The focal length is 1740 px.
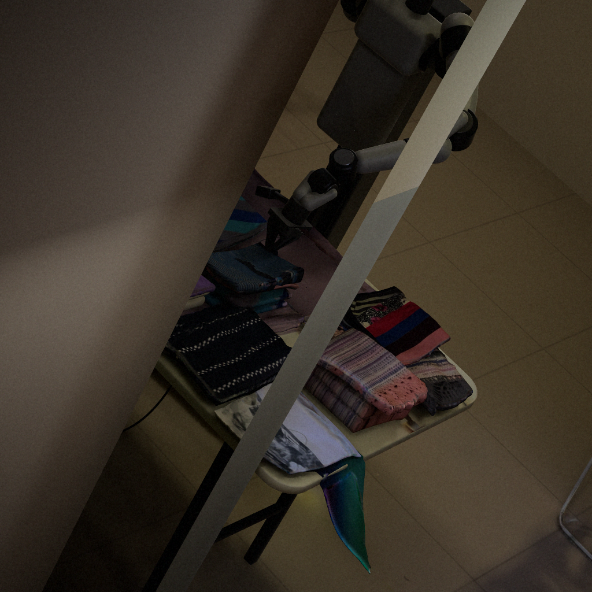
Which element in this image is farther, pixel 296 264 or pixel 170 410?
pixel 170 410

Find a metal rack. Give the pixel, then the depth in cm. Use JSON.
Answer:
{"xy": [575, 489], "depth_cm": 495.2}

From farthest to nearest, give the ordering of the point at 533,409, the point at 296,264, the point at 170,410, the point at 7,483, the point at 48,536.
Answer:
the point at 533,409 > the point at 170,410 > the point at 296,264 > the point at 48,536 > the point at 7,483

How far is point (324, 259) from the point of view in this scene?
412.0cm

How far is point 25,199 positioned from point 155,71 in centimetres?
28.6

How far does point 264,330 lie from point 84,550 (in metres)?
0.787

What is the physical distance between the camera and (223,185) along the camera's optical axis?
10.335ft

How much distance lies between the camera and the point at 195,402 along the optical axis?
3.563 meters

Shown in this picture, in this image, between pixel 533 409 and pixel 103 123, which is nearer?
pixel 103 123

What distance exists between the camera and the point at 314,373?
12.127 ft

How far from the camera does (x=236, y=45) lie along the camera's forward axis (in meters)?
2.849

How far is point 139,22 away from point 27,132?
0.234 meters

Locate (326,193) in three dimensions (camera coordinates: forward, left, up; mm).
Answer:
(3855, -67, 226)

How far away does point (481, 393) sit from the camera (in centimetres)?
528.9

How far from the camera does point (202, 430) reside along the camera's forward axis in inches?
182.46

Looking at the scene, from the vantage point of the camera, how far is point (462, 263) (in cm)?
580.8

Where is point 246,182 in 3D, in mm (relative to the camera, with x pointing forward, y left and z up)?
(3205, 91, 209)

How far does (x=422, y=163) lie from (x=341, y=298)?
312mm
